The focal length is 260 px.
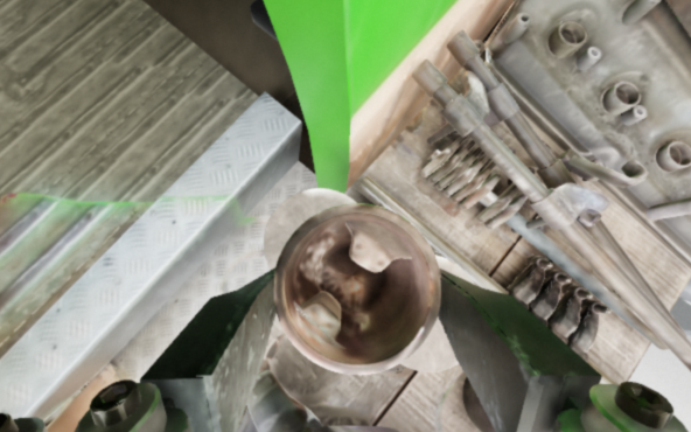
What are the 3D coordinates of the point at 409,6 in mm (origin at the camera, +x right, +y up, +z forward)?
(34, 110, 148)

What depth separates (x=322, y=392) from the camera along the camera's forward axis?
8.43 inches

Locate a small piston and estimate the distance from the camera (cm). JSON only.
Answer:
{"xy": [370, 316], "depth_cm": 11.6}

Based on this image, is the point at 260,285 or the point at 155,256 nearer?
the point at 260,285

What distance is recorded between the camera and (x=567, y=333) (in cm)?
21.3

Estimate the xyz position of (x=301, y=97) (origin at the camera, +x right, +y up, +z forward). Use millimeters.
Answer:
(-37, 96, 225)

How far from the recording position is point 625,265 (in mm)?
228

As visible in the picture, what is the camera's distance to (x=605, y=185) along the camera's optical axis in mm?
263

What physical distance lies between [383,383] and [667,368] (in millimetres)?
613

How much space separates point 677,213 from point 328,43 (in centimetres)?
32.6

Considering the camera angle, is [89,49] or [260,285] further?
[89,49]

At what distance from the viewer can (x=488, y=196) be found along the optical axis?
24.1cm

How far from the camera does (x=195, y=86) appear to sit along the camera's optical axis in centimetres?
42.6

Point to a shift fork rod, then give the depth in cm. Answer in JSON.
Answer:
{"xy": [593, 171], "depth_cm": 21.1}

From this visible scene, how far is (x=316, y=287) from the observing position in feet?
0.400

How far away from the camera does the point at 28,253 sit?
355 mm

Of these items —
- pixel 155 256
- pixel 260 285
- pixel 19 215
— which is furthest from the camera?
pixel 19 215

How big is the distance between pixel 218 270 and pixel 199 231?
0.209 meters

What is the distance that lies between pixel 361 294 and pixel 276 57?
0.456m
